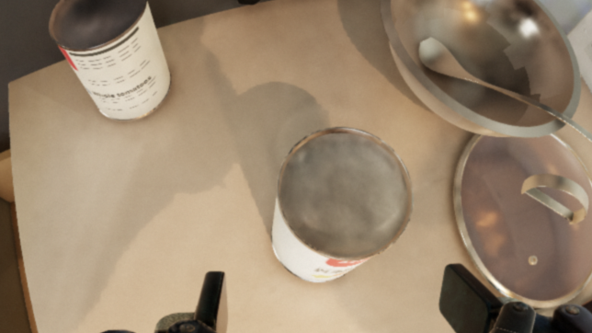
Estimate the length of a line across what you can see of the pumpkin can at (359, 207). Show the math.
Actual size ≈ 7.4 cm
Edge pixels: (276, 198), (411, 214)
Size in the image = √((411 − 276)² + (214 − 198)²) = 136 px
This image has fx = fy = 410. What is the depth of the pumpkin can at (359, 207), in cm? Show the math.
Distance = focal length × actual size ÷ size in the image = 410 × 7.4 ÷ 136 = 22.3 cm
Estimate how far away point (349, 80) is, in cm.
36.7
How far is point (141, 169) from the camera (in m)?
0.333
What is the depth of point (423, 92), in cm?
30.1
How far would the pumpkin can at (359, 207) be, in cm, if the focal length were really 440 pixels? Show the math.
Distance = focal length × actual size ÷ size in the image = 440 × 7.4 ÷ 136 = 23.9 cm
